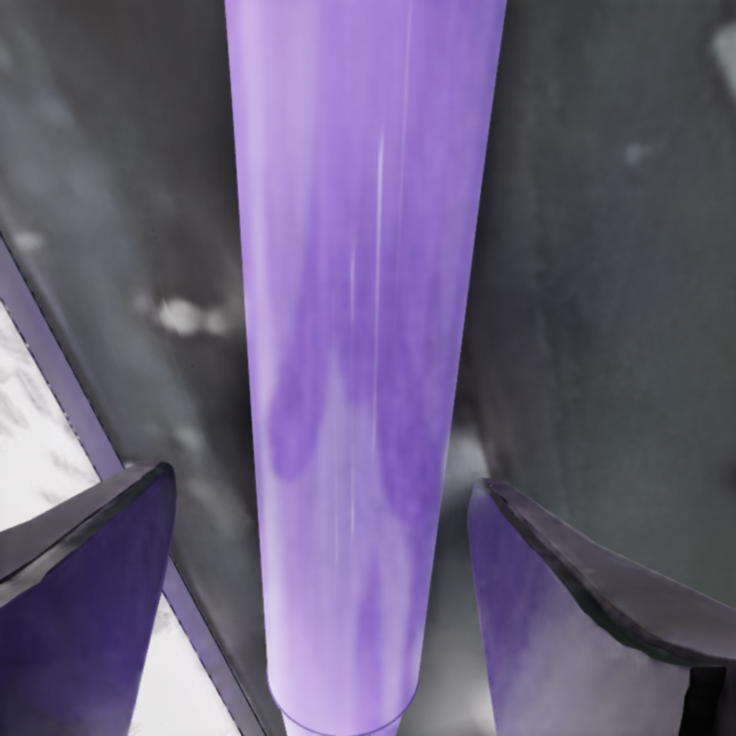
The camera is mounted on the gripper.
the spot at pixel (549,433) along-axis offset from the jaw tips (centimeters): 1.8
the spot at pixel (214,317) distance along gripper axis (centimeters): 2.5
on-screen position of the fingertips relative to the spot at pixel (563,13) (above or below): below
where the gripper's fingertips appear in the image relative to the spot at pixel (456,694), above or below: above
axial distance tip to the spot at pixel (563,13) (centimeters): 3.6
